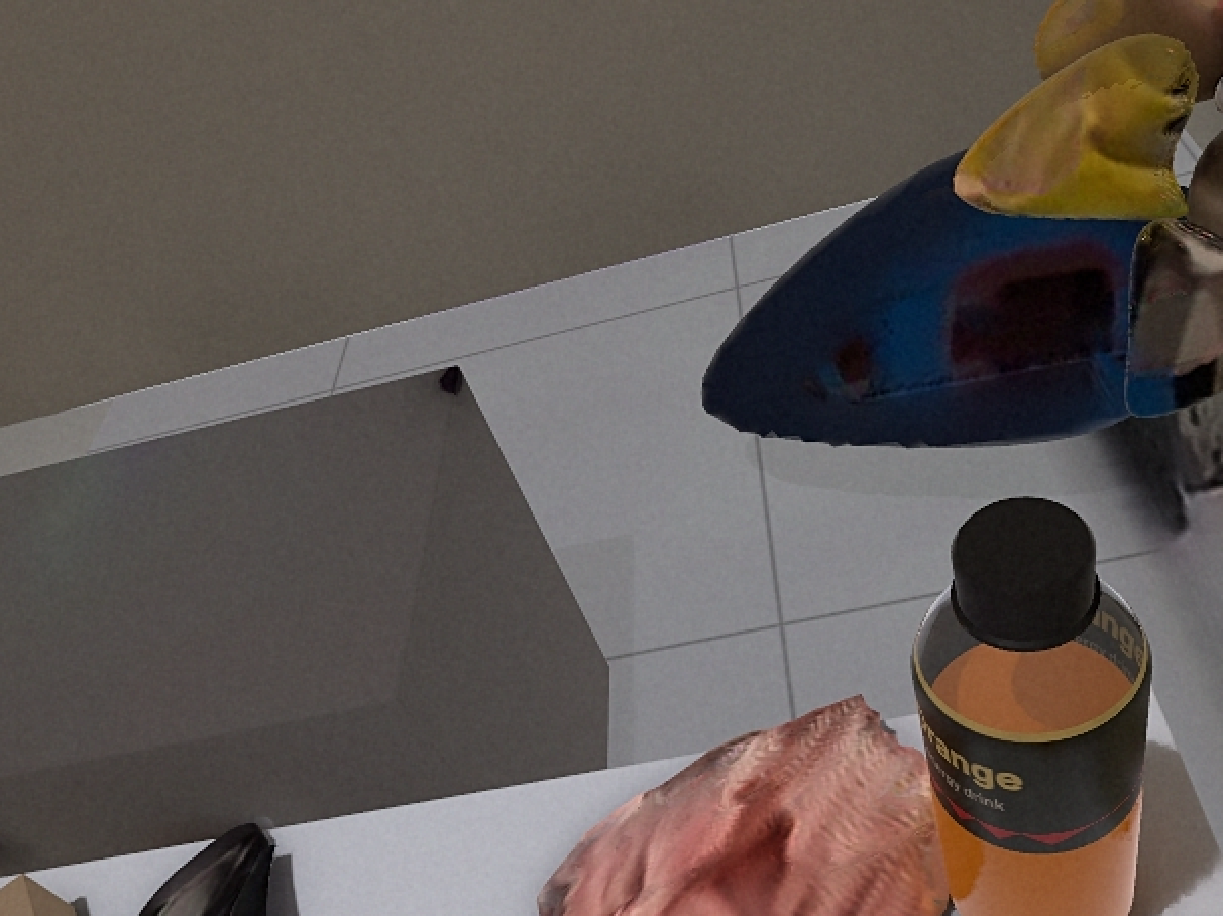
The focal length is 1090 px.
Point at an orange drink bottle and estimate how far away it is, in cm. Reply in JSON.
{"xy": [1046, 719], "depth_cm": 24.5}
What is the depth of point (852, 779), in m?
0.373
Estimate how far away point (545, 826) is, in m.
0.425
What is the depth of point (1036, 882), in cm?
29.5
